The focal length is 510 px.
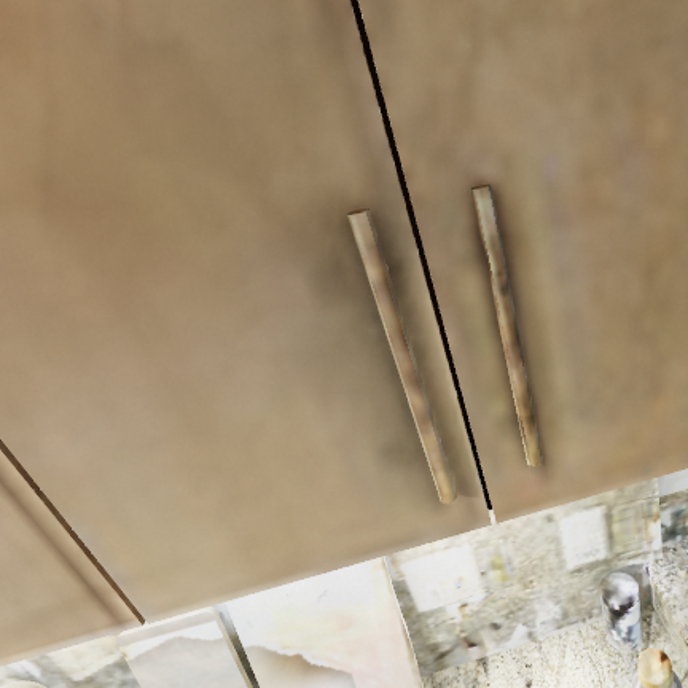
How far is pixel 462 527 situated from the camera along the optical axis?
1.268 ft

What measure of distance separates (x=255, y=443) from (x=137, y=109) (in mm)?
197

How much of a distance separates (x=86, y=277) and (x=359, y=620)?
65.4cm

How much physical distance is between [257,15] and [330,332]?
163mm

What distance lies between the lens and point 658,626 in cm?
74.3

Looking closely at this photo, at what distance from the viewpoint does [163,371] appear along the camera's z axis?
36.2cm

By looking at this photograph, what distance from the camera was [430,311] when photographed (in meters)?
0.325

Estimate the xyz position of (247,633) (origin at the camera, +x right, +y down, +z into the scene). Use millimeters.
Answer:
(-108, 426, 810)

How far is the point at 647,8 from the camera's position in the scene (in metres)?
0.245

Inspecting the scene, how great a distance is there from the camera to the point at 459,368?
1.104 ft

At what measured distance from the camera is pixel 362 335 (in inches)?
13.26

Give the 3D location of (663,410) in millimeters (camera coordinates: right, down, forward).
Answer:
(246, 51, 327)

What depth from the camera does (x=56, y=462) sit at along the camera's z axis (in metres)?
0.395

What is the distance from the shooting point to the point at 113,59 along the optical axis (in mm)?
302

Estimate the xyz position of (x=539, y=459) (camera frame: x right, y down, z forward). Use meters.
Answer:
(0.150, 0.087, 0.347)
